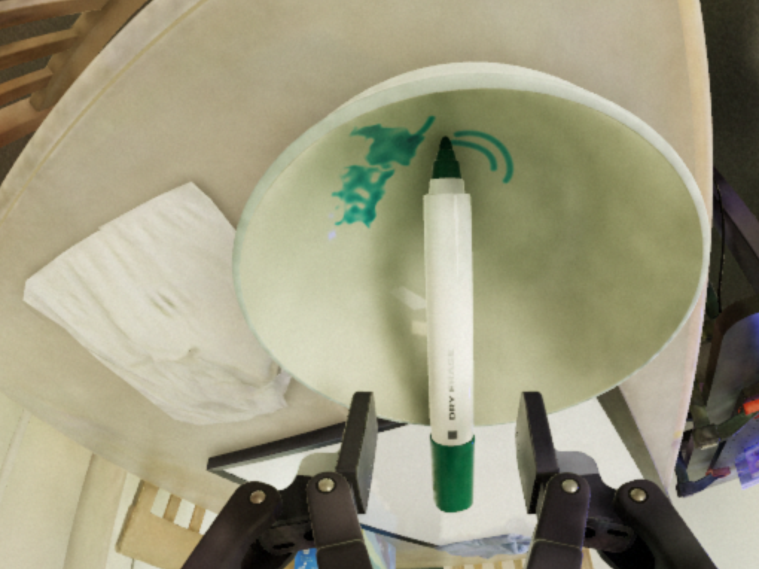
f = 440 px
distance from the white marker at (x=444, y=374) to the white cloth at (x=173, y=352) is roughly 205 mm
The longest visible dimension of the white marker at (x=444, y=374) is 120 mm.
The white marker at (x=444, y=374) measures 17 mm across.
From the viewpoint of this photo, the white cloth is 256 mm away.
